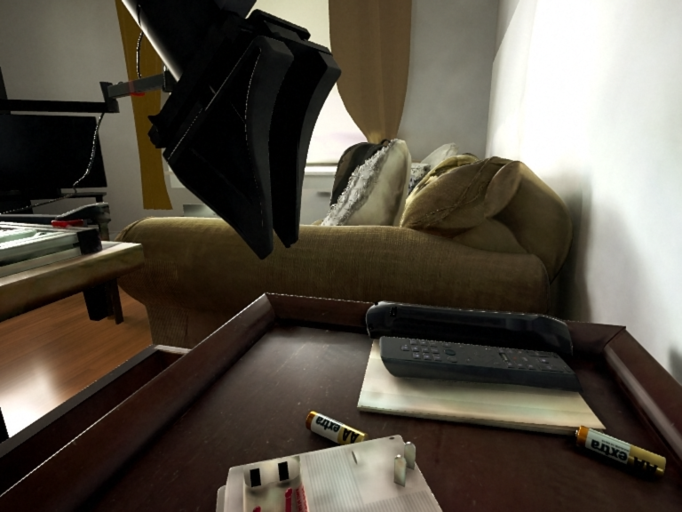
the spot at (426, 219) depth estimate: 734 mm
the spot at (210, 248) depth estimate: 787 mm
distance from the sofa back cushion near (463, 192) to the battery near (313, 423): 546 mm
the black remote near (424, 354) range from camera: 346 mm
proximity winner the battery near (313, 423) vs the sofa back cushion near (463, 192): The battery
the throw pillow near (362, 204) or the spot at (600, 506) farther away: The throw pillow near (362, 204)
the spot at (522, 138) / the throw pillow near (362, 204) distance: 743 mm
